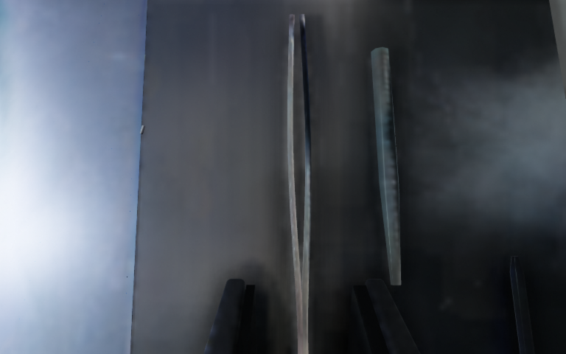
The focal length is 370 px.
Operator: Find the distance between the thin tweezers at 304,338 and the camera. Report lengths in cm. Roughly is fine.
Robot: ~9 cm.
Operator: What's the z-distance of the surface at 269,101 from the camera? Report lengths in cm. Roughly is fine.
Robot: ~11 cm.
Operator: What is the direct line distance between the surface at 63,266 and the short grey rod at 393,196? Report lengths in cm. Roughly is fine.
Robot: ~9 cm.
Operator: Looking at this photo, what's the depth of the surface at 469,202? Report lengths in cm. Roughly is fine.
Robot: ~11 cm.
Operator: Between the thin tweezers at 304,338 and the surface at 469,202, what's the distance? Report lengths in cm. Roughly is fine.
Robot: ~6 cm.
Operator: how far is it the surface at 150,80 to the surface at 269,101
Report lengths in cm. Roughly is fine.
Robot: ~4 cm.
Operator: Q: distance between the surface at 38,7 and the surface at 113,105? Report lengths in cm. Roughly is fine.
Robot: ~4 cm.
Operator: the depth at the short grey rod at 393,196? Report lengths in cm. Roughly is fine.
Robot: ~10 cm.
